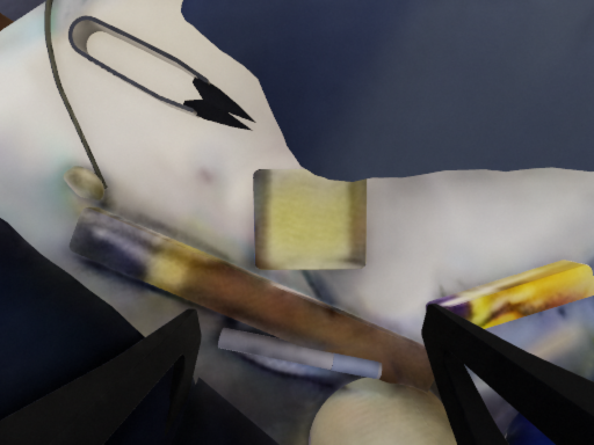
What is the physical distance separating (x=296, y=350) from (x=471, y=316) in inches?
3.78

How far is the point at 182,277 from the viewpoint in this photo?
6.28 inches

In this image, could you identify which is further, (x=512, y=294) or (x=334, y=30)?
(x=512, y=294)

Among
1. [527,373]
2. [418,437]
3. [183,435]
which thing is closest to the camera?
[527,373]

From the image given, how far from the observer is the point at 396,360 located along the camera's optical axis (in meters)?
0.162

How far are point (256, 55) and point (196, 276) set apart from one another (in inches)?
4.81

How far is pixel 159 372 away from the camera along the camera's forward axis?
0.074 m

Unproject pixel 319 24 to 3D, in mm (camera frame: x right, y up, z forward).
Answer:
(5, 42, 62)

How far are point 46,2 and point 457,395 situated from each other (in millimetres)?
251

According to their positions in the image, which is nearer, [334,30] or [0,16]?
[334,30]

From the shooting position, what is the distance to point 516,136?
0.234 feet

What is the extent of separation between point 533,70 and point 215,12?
0.072 m

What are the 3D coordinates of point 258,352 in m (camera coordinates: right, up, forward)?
(-0.022, -0.072, 0.160)

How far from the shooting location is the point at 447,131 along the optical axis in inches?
2.73

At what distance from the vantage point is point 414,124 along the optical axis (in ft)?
0.221

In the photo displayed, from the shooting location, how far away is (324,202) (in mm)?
152

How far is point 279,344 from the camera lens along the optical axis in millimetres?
161
